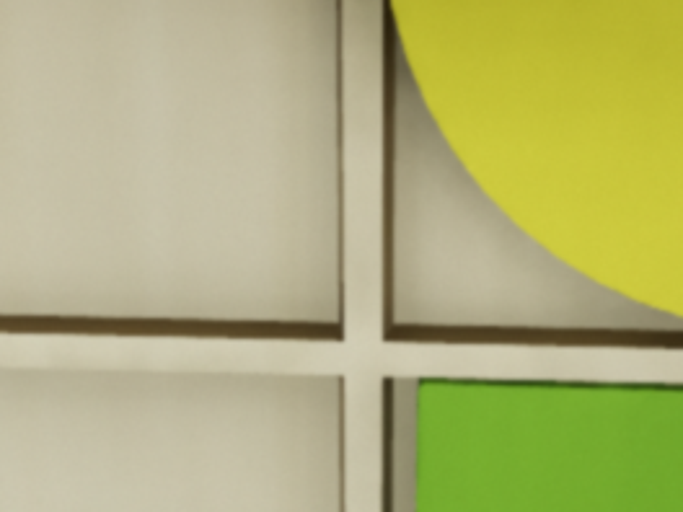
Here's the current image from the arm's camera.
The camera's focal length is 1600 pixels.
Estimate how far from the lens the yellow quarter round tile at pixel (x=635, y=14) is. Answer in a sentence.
The z-distance from the camera to the yellow quarter round tile at pixel (x=635, y=14) is 8.6 cm.
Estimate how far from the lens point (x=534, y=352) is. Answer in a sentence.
The z-distance from the camera to point (x=534, y=352) is 9.6 cm.
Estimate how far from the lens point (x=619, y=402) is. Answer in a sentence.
The z-distance from the camera to point (x=619, y=402) is 9.5 cm.
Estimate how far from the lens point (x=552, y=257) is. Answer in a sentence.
The z-distance from the camera to point (x=552, y=257) is 9.6 cm.
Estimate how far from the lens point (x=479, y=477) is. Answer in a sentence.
The z-distance from the camera to point (x=479, y=477) is 9.8 cm.
